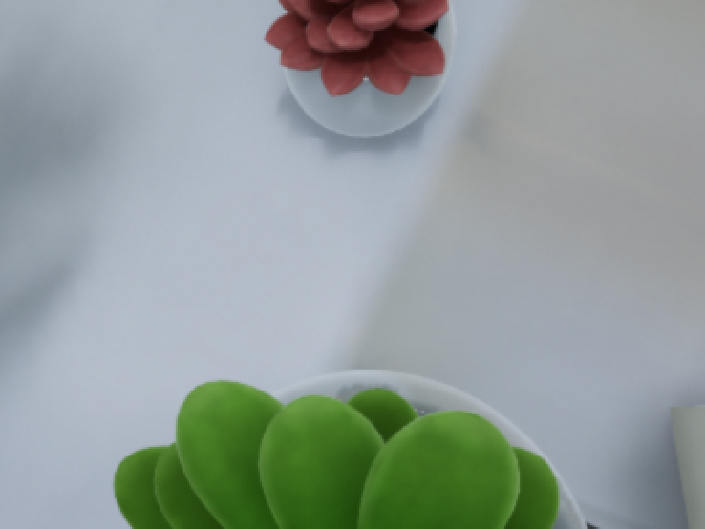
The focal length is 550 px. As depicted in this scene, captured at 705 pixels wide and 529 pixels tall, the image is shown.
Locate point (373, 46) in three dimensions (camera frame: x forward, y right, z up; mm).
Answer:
(196, 5, 70)

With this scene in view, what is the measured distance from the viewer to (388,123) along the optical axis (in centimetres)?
21.3

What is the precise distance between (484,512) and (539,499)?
0.049ft

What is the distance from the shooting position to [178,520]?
0.06 m

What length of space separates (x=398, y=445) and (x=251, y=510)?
1.9 cm

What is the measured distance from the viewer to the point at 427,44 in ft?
0.62

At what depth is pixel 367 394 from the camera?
0.07m

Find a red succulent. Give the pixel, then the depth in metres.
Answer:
(356, 77), 0.191 metres

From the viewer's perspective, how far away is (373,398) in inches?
2.56

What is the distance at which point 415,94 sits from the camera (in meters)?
0.20

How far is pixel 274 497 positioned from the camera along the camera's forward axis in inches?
1.94

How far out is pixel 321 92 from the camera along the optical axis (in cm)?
20.3

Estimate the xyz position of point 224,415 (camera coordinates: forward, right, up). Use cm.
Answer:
(5.1, -1.3, -1.5)
